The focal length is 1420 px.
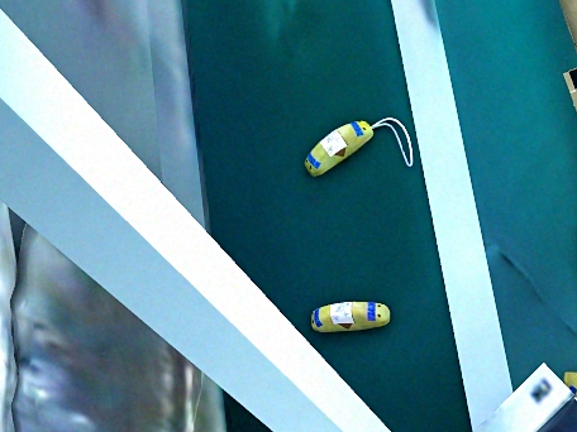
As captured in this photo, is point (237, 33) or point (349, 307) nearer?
point (349, 307)

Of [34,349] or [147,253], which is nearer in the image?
[147,253]

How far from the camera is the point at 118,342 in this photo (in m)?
1.585

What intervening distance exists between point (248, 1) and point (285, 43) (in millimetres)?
91

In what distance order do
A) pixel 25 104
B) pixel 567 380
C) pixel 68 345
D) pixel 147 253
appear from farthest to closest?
pixel 68 345
pixel 567 380
pixel 147 253
pixel 25 104

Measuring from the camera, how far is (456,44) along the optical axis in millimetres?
1735

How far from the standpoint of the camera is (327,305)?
5.435 feet

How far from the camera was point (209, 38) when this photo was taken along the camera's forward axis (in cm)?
187.3

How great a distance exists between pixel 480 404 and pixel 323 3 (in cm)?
58.9

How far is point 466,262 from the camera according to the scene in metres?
1.611

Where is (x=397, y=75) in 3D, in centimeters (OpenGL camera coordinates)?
(13.5, 17.4, -175.6)

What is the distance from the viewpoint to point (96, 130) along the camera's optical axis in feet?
2.027

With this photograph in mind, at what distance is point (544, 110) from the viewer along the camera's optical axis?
1659 millimetres

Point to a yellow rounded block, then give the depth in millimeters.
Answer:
(334, 153), 1712 millimeters

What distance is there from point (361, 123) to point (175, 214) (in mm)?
1044

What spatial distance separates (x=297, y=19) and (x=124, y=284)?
119.6cm

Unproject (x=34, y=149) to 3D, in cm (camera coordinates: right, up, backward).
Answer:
(-10.0, 2.6, -56.4)

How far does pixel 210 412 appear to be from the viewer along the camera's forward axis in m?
1.636
